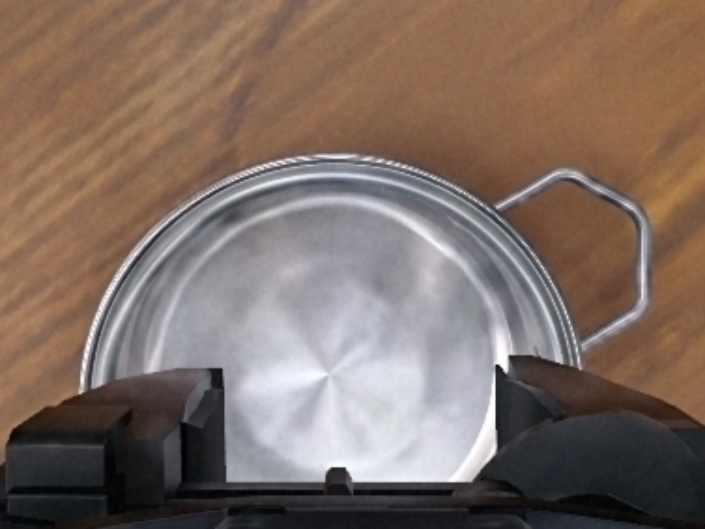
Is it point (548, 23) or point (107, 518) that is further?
point (548, 23)

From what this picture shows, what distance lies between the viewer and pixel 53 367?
8.68 inches

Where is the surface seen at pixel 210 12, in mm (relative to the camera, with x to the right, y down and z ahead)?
(-31, -55, 213)

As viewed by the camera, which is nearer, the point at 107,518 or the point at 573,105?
the point at 107,518

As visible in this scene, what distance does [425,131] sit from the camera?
0.720 ft

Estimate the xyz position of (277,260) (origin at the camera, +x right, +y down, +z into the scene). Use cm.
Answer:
(-1.7, -0.1, 21.9)

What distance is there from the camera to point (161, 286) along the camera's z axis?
21.6 cm

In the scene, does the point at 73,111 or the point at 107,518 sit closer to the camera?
the point at 107,518

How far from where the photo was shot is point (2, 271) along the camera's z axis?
217 millimetres

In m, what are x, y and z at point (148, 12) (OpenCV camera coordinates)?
(-0.044, -0.055, 0.213)

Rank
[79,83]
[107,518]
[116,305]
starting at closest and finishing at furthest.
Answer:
1. [107,518]
2. [116,305]
3. [79,83]

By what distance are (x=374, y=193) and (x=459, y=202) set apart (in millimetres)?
30

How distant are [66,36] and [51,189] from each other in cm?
3.3

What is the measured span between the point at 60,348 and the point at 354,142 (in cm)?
8.0

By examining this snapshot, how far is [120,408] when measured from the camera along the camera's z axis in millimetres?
116

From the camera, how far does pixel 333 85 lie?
0.712 ft

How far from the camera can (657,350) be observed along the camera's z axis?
229mm

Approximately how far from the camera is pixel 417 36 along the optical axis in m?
0.217

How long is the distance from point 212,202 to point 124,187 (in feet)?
0.120

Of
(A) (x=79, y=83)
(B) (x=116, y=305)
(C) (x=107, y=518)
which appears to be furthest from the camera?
(A) (x=79, y=83)

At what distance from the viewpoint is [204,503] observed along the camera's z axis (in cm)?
9.1

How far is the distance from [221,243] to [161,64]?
41 mm

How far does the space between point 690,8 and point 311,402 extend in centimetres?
12.2
